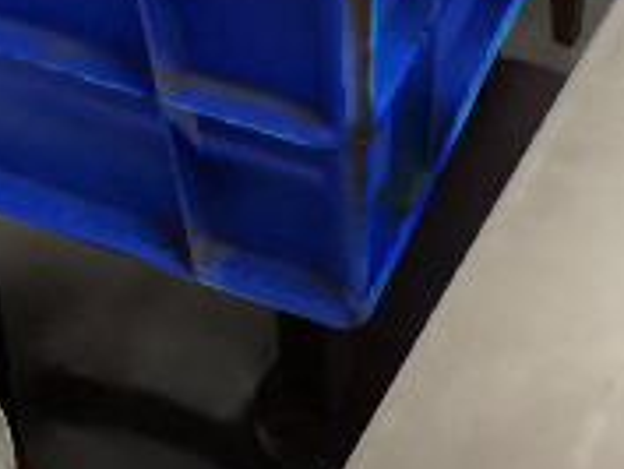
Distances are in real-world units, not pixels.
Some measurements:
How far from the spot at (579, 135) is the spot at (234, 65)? The distance of the spot at (234, 65) from the spot at (579, 135) is about 160 mm.
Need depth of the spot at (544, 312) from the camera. The spot at (544, 312) sits 241 mm from the camera.
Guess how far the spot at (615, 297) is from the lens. Measured from the camera, the spot at (615, 297) is 242 mm away.
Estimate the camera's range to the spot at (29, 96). Along the camera's viewing axis, the spot at (29, 96) is 470 mm out.
